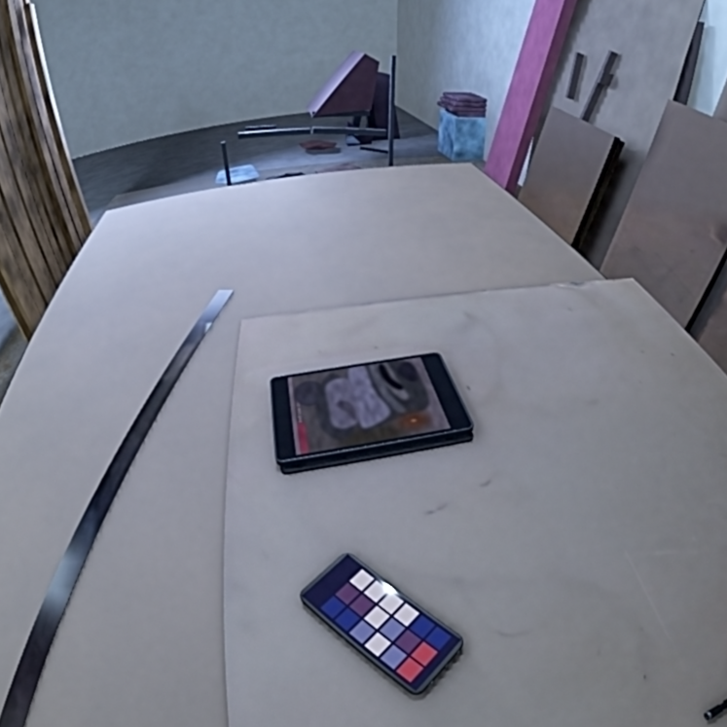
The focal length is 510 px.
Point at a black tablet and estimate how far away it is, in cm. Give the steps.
Location: (332, 408)
Opposite edges: (272, 427), (460, 395)
Span in the image = sqrt((460 - 272)^2 + (427 - 395)^2) = 191 px
Real span: about 25.6 cm
Distance = focal length * real span / span in the image = 510 * 25.6 / 191 = 68.4 cm
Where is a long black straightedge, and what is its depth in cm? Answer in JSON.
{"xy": [43, 644], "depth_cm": 39.9}
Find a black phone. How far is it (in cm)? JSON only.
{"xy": [412, 657], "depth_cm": 43.3}
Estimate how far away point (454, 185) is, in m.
1.407
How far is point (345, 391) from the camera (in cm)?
69.9
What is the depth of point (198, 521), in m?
0.549
